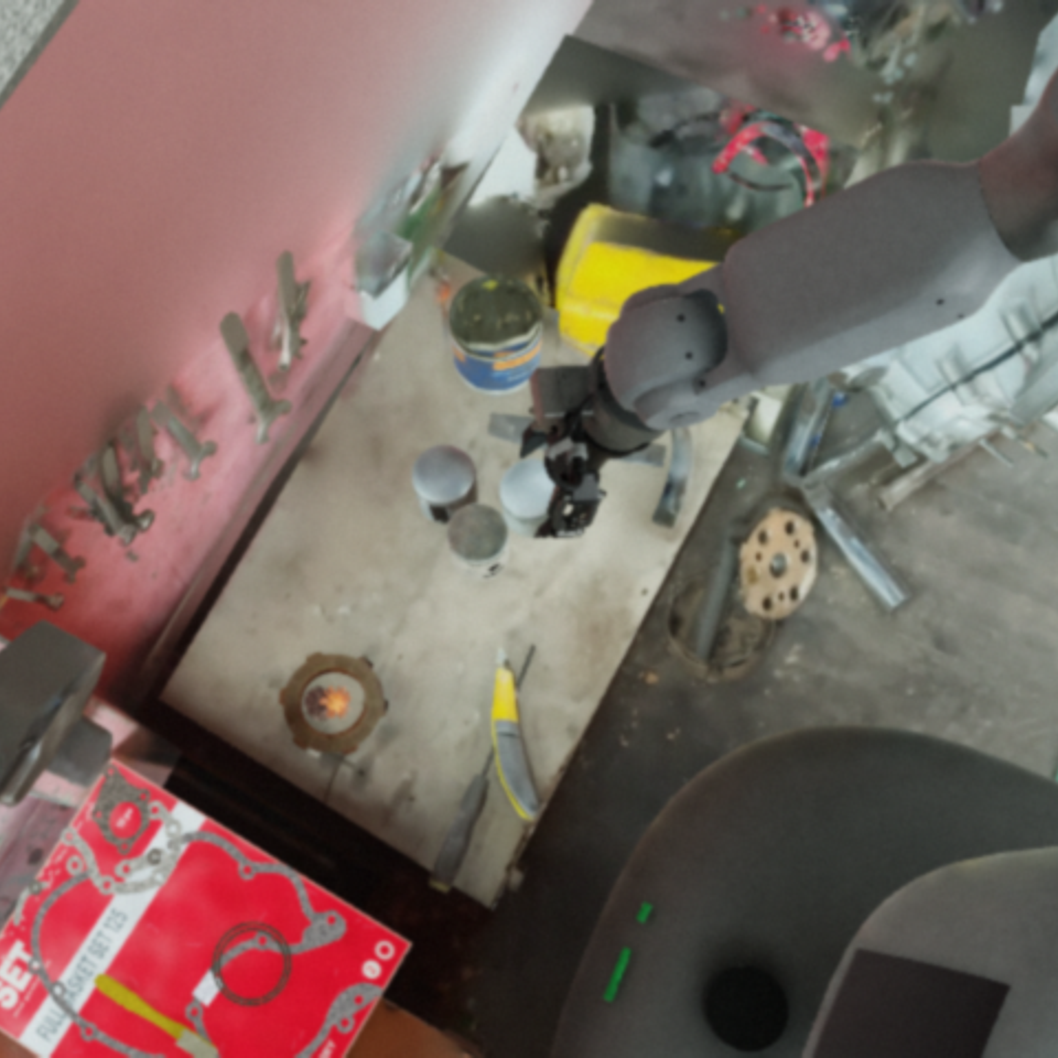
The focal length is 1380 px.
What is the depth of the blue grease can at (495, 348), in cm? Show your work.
Actual span ~ 12.1 cm
Edges: (495, 273), (495, 396)
Span in pixels = 396 - 273 = 123 px
Distance from the camera = focal length * actual span / span in pixels = 1380 * 12.1 / 123 = 135.8 cm
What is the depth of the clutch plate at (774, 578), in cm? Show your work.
Actual span ~ 12.0 cm
Edges: (758, 619), (795, 509)
Span in pixels = sqrt((795 - 758)**2 + (619 - 509)**2) = 116 px
Distance from the camera = focal length * actual span / span in pixels = 1380 * 12.0 / 116 = 142.8 cm
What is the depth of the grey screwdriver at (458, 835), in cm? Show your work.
Actual span ~ 13.5 cm
Edges: (437, 890), (494, 747)
Span in pixels = sqrt((494 - 437)**2 + (890 - 747)**2) = 154 px
Distance from the camera = focal length * actual span / span in pixels = 1380 * 13.5 / 154 = 121.0 cm
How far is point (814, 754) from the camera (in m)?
1.108
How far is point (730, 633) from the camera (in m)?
1.391
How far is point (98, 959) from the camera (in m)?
1.142
